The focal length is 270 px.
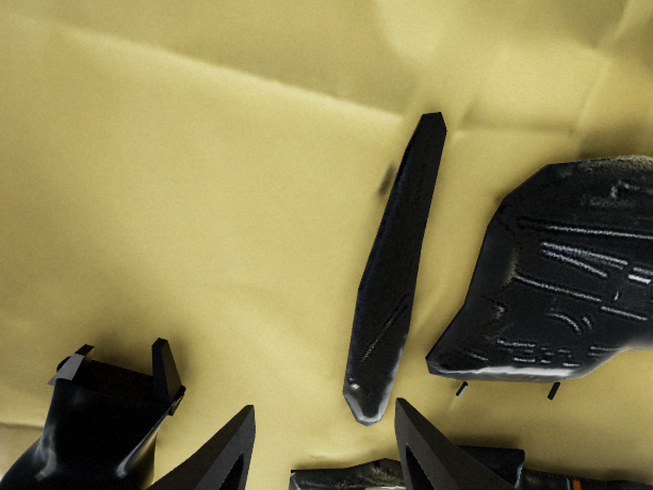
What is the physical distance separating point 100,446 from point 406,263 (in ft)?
0.52

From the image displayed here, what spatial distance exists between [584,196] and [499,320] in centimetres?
6.3

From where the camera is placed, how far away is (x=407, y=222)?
0.12 meters

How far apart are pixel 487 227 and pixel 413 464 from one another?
99 millimetres

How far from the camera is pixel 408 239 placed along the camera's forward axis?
0.12 metres

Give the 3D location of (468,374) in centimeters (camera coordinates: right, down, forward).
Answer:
(7.4, 6.8, 14.1)

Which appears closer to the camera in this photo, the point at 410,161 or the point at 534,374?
the point at 410,161

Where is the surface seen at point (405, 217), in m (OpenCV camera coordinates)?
(0.035, -0.012, 0.120)

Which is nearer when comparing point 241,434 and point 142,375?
point 241,434

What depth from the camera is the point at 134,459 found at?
0.422 ft

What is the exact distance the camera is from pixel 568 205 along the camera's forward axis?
0.11 m

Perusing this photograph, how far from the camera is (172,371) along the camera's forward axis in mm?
138

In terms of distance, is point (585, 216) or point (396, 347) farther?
point (396, 347)

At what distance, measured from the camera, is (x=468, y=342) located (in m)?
0.14

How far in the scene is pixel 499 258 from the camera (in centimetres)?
12.3

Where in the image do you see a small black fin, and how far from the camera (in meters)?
(382, 307), 0.134 meters

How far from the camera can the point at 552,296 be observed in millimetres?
123

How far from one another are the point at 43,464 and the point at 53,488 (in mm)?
11
